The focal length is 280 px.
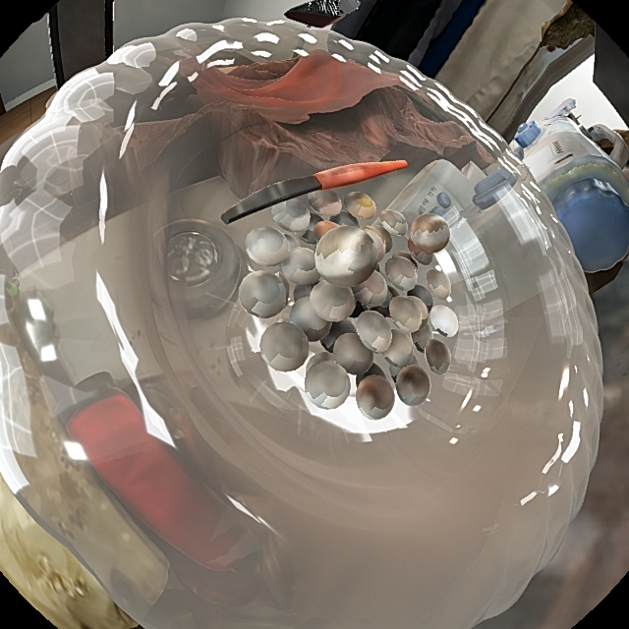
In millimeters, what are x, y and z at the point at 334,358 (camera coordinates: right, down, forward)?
(7, 16, 103)

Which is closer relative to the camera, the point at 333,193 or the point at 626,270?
the point at 333,193

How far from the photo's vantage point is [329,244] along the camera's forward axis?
0.08 metres

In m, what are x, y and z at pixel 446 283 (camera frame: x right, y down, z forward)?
(0.066, -0.015, 0.129)

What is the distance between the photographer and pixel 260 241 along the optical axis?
0.316ft

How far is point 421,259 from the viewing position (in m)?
0.13

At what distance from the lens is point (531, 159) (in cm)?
14.4

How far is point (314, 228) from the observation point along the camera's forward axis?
0.386 feet

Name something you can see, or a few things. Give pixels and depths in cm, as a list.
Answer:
- shiny bobble (349,267): 7.7 cm
- hanging navy blue garment (454,35): 31.3 cm

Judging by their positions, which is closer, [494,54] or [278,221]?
[278,221]

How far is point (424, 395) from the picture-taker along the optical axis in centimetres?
10.2

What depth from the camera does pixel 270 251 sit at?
9.7 cm

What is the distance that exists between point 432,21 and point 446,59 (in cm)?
9.6

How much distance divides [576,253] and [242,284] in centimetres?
18.2

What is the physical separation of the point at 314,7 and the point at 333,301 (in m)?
0.28

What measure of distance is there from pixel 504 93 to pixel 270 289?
636 mm

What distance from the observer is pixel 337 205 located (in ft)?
0.39

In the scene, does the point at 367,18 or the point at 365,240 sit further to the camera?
the point at 367,18
